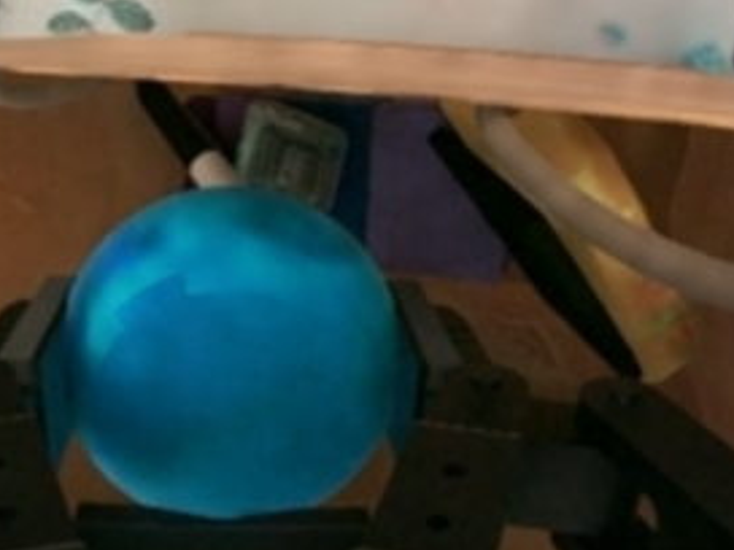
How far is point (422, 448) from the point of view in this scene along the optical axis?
0.090 m

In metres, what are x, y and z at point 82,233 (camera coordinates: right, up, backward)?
(-0.092, 0.013, -0.267)

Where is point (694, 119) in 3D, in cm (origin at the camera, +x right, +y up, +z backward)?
(3.9, 1.7, -9.4)

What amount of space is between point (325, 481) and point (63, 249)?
6.28 inches

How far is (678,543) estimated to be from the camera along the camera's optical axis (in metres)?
0.092

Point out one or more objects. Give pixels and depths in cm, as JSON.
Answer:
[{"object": "blue ball", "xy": [214, 416], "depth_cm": 11.7}]

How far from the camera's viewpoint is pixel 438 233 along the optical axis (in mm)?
294

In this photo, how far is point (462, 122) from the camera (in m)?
0.256

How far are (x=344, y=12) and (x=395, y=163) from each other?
94mm

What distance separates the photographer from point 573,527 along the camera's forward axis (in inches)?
4.47

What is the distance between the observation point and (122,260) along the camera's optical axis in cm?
12.5

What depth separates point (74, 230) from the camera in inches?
10.24

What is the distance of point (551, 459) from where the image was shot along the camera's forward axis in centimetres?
11.1
